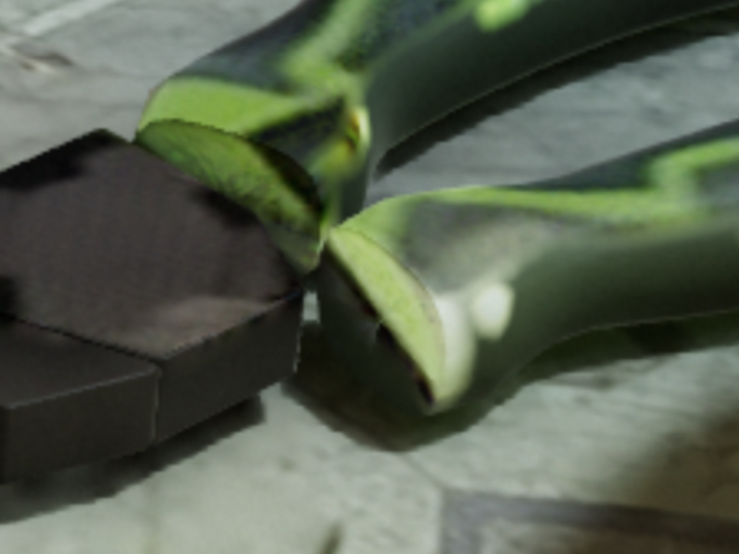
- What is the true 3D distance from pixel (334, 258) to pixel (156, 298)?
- 2.6 cm
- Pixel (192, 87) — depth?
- 72.3 cm
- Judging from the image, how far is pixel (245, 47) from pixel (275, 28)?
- 0.7 cm
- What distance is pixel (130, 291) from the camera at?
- 69.5 cm
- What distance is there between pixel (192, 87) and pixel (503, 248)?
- 4.6 cm
